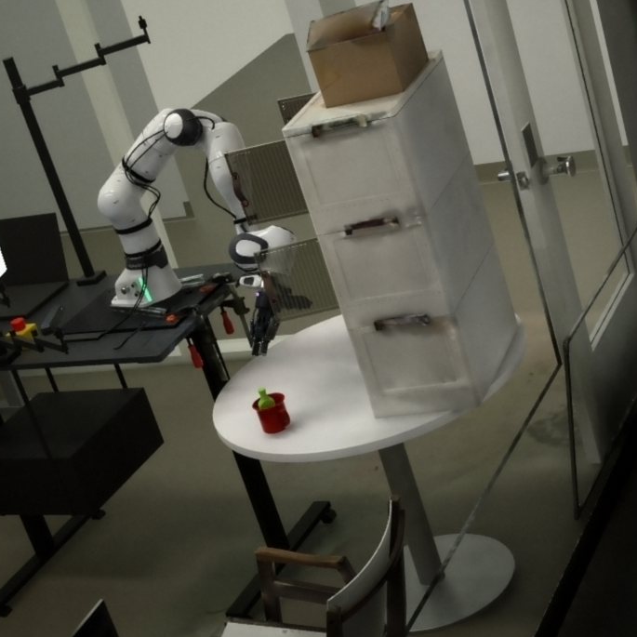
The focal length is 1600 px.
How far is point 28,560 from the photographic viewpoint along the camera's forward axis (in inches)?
224.06

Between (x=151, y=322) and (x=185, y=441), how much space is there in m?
1.588

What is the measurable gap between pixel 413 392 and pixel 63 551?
2.003 m

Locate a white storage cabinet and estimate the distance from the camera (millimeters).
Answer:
(378,260), 4018 millimeters

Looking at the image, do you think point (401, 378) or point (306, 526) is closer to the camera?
point (401, 378)

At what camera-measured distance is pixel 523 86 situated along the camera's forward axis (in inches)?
188.39

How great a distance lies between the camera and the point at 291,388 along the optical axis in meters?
4.572

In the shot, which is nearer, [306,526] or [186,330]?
[186,330]

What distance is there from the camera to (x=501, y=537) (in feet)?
16.206

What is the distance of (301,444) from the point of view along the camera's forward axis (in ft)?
13.850

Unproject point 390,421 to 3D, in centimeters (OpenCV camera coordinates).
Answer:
(18.7, 27.0, 419.3)

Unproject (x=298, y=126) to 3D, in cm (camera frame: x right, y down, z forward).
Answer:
(-5.0, -46.8, 392.0)

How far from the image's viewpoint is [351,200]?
396.3 centimetres

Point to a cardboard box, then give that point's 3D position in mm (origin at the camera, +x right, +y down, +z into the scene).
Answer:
(353, 53), at (86, -647, 3917)

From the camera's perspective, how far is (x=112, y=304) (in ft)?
15.822

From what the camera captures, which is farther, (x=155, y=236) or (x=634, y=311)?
(x=634, y=311)

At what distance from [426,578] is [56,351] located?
1287mm

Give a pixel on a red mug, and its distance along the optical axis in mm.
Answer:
(280,420), 4314 mm

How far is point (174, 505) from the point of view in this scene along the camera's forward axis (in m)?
5.752

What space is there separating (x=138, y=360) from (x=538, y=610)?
1335 mm
